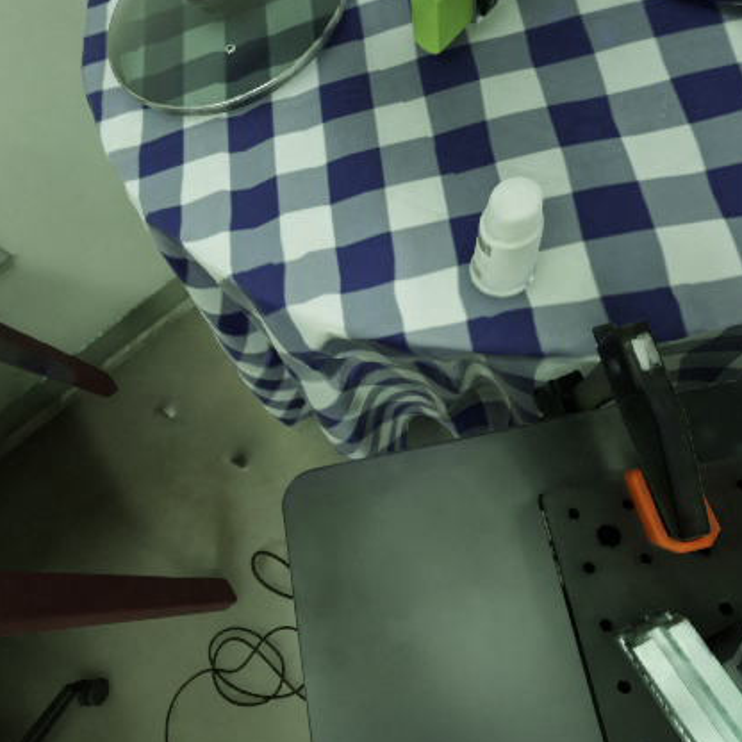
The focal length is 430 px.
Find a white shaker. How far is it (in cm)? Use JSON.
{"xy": [521, 197], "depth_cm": 23.8}
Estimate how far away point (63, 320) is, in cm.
106.4
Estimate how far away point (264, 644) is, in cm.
100.4
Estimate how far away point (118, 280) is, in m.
1.072
